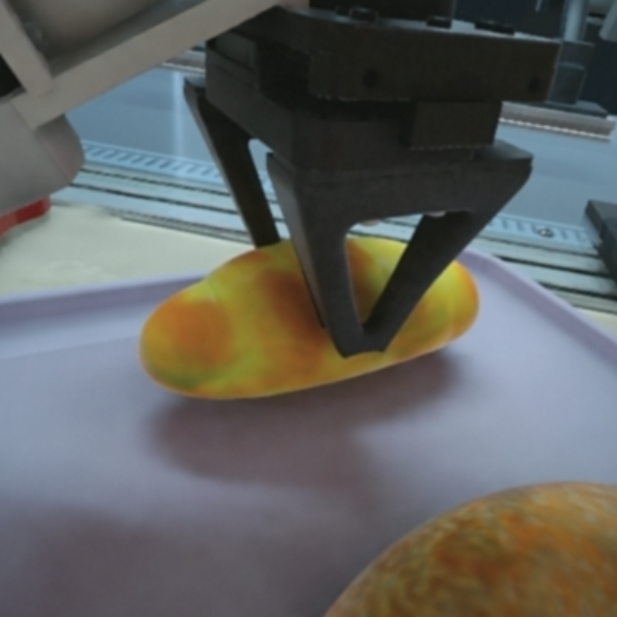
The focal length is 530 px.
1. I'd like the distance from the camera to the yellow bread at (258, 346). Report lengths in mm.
159 millimeters.
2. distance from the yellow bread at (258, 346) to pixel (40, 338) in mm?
102 millimeters.
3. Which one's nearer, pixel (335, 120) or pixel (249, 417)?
Pixel (335, 120).
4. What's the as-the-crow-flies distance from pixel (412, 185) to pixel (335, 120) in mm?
26 millimeters.
